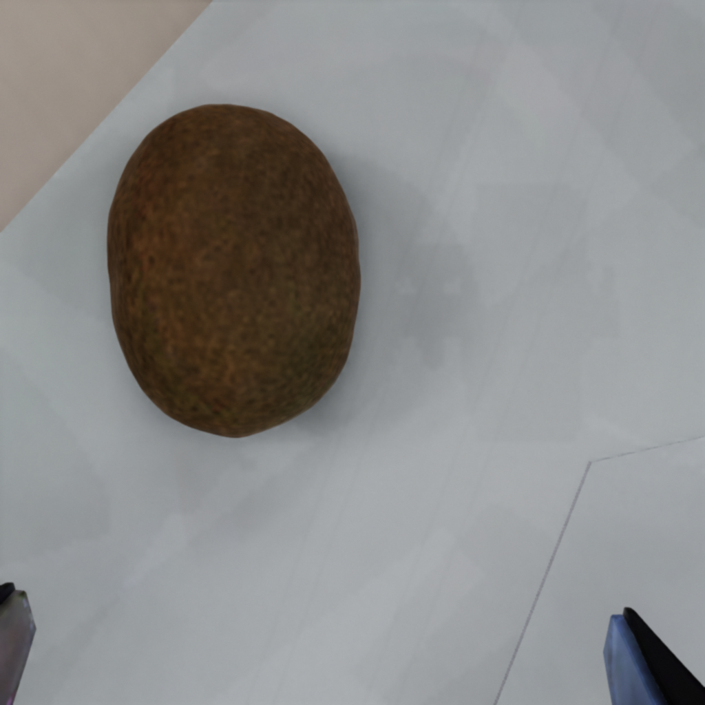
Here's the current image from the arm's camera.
### I'm curious how wide the brown kiwi is. Use millimeters. Return JSON.
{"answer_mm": 51}

### What depth does the camera see the brown kiwi at? Use millimeters. Return JSON.
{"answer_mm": 143}

